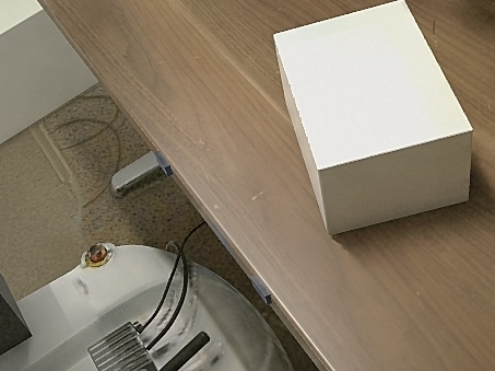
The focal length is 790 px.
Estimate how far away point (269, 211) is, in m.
0.644
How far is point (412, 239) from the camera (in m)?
0.598
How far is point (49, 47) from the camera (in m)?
2.014
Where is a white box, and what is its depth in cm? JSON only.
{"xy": [360, 118], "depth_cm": 57.8}
